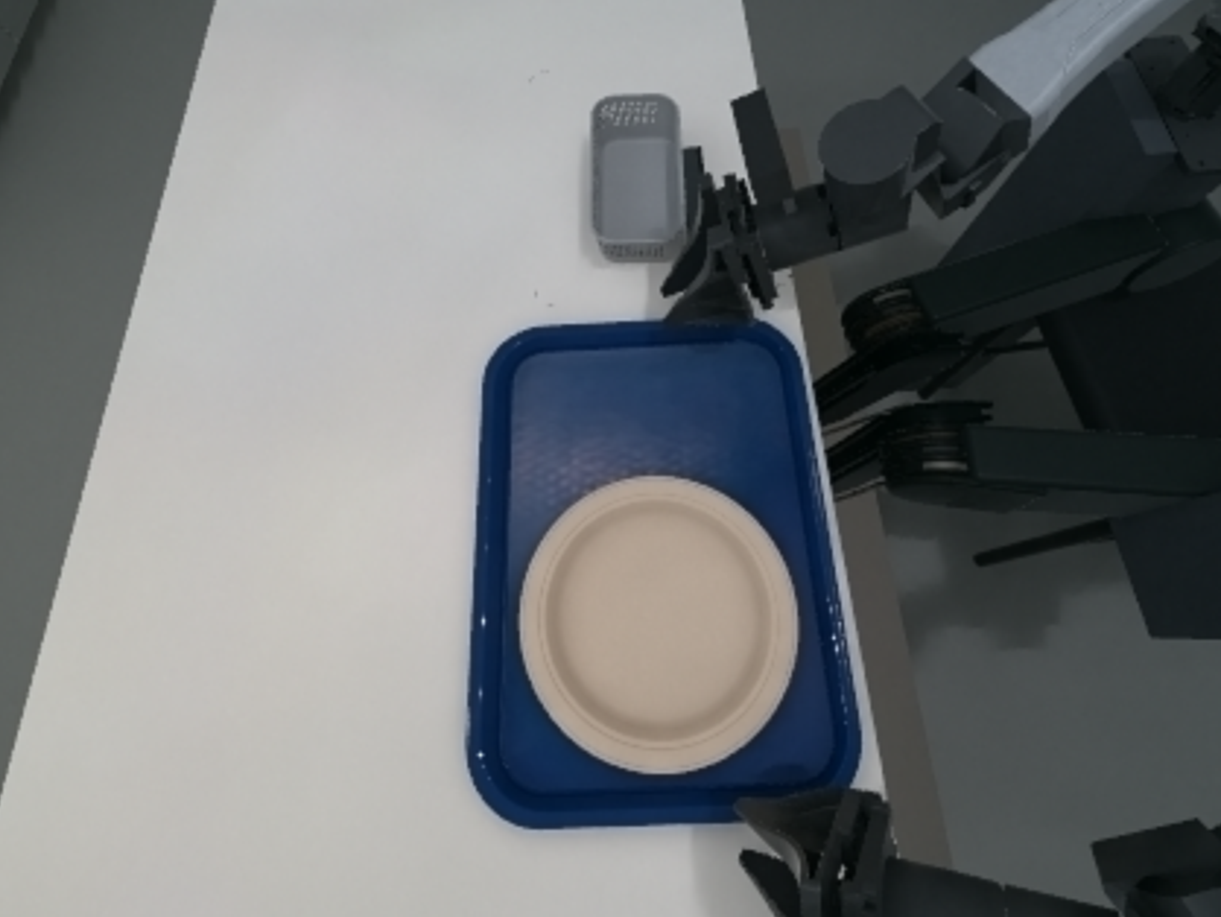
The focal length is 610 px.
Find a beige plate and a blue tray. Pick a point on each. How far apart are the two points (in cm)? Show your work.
Beige plate: pixel (679, 585), depth ≈ 52.2 cm
Blue tray: pixel (559, 439), depth ≈ 57.8 cm
Offset in the image plane ≈ 16.1 cm
Depth offset = 57.8 - 52.2 = 5.6 cm
Straight-line distance = √(offset in the image plane² + depth offset²) = √(16.1² + 5.6²) = 17.0 cm
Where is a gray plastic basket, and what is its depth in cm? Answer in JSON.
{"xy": [623, 173], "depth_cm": 69.1}
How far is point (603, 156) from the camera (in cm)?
70.0
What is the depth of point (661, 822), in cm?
45.2
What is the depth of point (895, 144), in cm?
37.8
